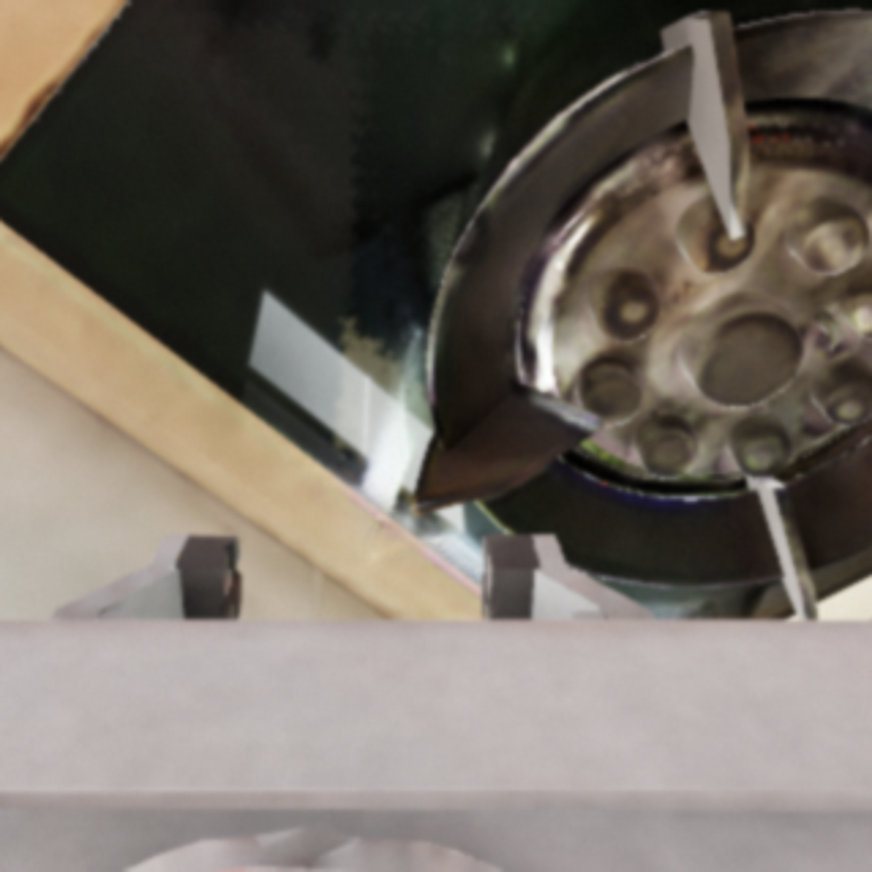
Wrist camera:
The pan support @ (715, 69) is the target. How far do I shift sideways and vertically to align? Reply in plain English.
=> For the TCP to aim directly at the pan support @ (715, 69), the required in-plane correction is 9.3 centimeters right and 9.9 centimeters up.
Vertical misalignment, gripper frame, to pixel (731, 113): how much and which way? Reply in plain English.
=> The up/down move of the end effector in its own frame that lines it up with pixel (731, 113) is 8.8 centimeters up.
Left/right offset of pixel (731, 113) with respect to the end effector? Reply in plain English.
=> With respect to the gripper tips, the lateral displacement of pixel (731, 113) is 9.9 centimeters right.
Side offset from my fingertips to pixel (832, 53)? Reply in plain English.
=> The arm's lateral step to align the jaws with pixel (832, 53) is 13.8 centimeters right.
